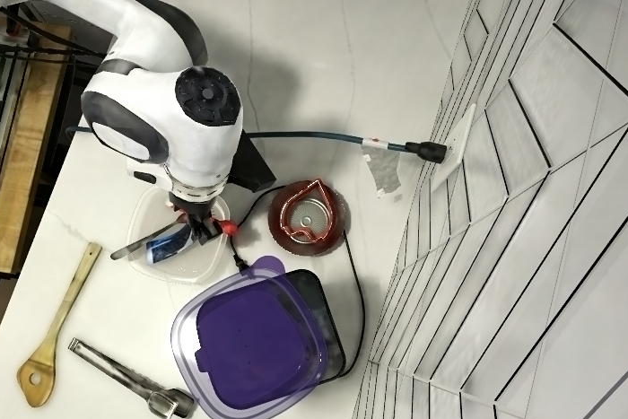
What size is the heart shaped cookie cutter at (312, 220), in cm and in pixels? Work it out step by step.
True size ~ 9.6 cm
Opposite edges: (294, 193), (325, 240)
Size in pixels = sqrt((325 - 294)**2 + (240 - 193)**2) = 56 px
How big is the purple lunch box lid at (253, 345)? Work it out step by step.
True size ~ 17.1 cm
Opposite edges: (185, 384), (311, 312)
Size in pixels = sqrt((311 - 185)**2 + (384 - 312)**2) = 145 px
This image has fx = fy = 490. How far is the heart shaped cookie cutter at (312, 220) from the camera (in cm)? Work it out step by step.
Distance from the camera = focal length * true size / size in pixels = 490 * 9.6 / 56 = 84.0 cm
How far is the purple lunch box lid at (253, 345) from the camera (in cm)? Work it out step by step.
Distance from the camera = focal length * true size / size in pixels = 490 * 17.1 / 145 = 57.8 cm
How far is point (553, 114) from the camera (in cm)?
33.2
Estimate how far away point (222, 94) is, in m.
0.511
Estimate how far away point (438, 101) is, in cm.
90.2
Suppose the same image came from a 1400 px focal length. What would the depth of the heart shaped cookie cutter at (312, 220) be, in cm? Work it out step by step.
Distance from the camera = focal length * true size / size in pixels = 1400 * 9.6 / 56 = 240.0 cm
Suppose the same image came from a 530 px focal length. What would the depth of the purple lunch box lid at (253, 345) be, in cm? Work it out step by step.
Distance from the camera = focal length * true size / size in pixels = 530 * 17.1 / 145 = 62.5 cm
